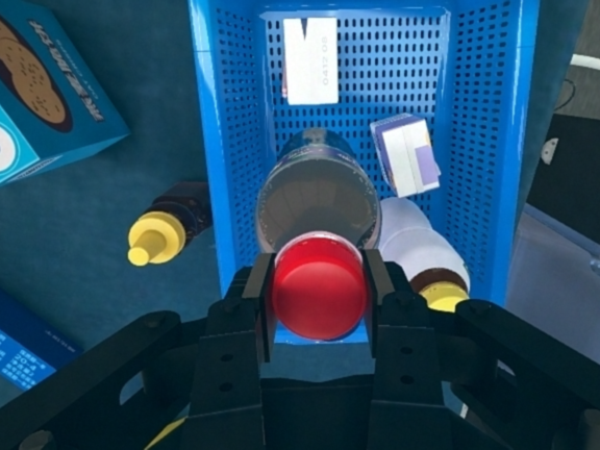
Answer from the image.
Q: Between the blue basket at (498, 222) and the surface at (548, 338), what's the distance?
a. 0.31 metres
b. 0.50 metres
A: a. 0.31 metres
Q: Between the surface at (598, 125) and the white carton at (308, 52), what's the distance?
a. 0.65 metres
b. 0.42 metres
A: b. 0.42 metres
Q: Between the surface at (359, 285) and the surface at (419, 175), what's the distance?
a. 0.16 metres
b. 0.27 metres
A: b. 0.27 metres
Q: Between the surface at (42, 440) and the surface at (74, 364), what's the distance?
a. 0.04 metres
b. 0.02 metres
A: b. 0.02 metres
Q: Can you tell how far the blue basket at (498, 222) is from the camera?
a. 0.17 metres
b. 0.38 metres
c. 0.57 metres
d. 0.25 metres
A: b. 0.38 metres
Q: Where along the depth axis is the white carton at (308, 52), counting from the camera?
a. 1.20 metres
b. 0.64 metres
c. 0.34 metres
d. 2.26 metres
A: c. 0.34 metres
